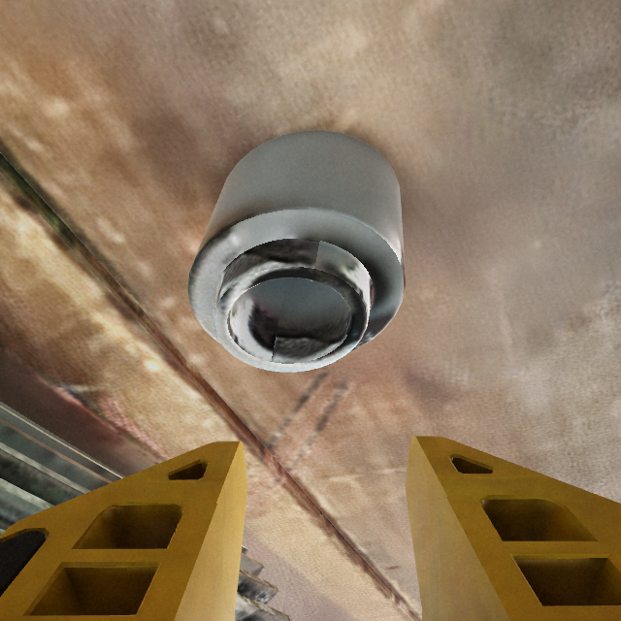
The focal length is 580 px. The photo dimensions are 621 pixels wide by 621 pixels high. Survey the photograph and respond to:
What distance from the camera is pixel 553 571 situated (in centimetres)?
6.8

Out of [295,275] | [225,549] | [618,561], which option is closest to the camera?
[618,561]

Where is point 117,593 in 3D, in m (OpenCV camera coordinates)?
(-0.023, 0.033, 0.069)

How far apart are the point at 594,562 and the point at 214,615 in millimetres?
48

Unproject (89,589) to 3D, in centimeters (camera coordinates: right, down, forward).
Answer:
(-2.6, 3.3, 6.8)

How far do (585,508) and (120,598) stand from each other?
0.059 metres

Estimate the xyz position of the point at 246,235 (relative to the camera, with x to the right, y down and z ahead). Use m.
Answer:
(-0.019, -0.022, 0.174)

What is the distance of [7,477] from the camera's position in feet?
0.756

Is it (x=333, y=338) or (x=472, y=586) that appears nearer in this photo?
(x=472, y=586)

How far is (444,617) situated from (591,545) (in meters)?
0.024

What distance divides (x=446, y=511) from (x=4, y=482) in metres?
0.190

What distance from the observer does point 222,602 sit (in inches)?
3.27

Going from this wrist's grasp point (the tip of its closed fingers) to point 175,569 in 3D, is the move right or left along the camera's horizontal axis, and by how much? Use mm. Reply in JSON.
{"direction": "left", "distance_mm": 18}

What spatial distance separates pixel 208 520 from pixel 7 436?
20.9cm

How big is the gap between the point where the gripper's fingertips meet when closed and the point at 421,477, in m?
0.018

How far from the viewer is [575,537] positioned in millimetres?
73

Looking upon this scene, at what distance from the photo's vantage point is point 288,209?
0.168 meters

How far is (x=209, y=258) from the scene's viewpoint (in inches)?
7.12

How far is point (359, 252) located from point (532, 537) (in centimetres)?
10.5

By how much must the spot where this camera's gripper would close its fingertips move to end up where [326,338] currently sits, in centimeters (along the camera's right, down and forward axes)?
(0.2, -1.8, 8.9)

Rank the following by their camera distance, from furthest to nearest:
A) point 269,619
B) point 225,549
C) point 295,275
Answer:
point 269,619 > point 295,275 > point 225,549

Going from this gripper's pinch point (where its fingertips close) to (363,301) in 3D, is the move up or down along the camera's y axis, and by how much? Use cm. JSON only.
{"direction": "up", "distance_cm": 3.0}

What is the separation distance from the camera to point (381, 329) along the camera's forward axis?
0.195 meters

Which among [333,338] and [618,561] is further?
[333,338]

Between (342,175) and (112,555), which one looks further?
(342,175)

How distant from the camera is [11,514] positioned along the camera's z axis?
21.5 centimetres

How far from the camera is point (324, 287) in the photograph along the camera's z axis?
21.4cm
